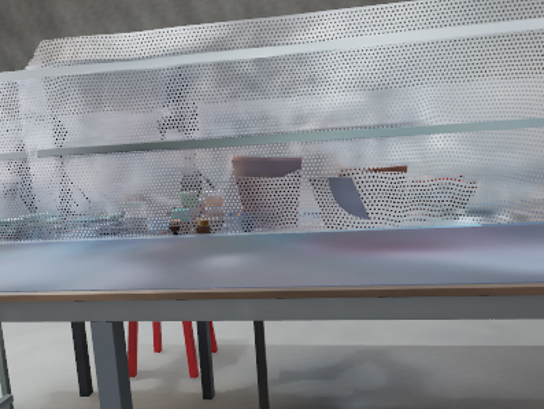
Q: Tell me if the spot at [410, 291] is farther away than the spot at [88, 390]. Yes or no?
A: No
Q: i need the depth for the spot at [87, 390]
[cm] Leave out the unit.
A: 237
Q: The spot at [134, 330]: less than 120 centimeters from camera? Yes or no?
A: No
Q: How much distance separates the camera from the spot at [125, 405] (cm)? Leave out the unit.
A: 84
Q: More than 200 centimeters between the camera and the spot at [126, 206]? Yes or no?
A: No
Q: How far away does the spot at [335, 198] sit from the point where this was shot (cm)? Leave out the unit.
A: 135
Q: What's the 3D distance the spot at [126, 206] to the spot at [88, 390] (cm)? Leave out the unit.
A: 132
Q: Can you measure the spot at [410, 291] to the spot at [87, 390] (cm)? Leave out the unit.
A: 212
